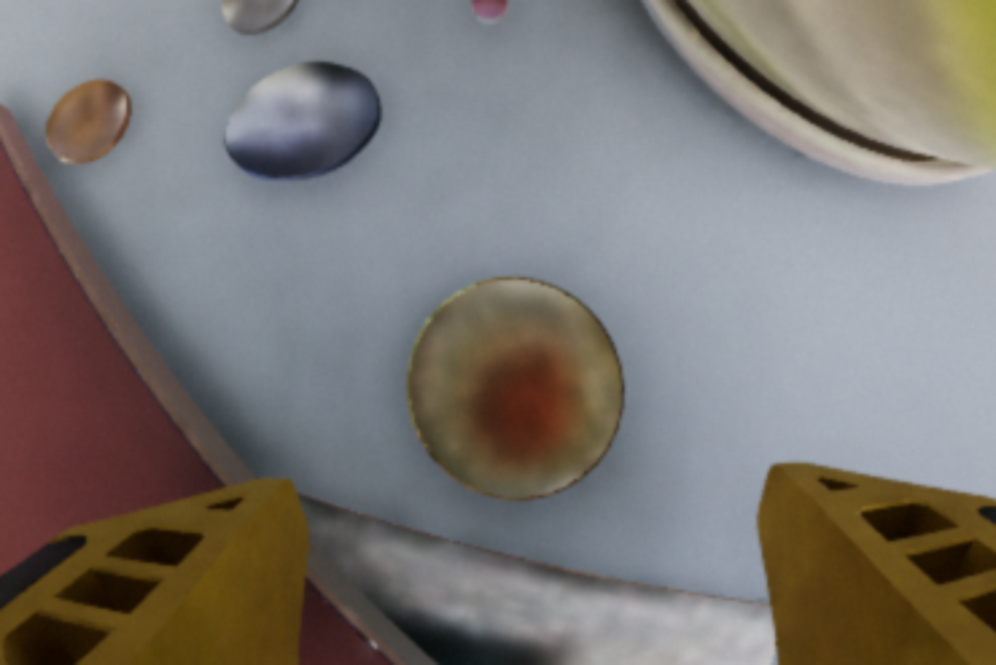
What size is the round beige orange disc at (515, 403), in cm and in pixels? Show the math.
Actual size ≈ 4.6 cm
Edge pixels: (515, 277), (515, 500)
Apparent size = 500 - 277 = 223 px
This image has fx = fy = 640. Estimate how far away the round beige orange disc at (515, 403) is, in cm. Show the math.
Depth = focal length × actual size / apparent size = 640 × 4.6 / 223 = 13.2 cm
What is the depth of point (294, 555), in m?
0.089
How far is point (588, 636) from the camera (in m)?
0.123
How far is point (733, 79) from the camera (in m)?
0.130
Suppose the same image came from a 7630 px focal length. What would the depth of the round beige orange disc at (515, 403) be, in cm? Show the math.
Depth = focal length × actual size / apparent size = 7630 × 4.6 / 223 = 157.4 cm
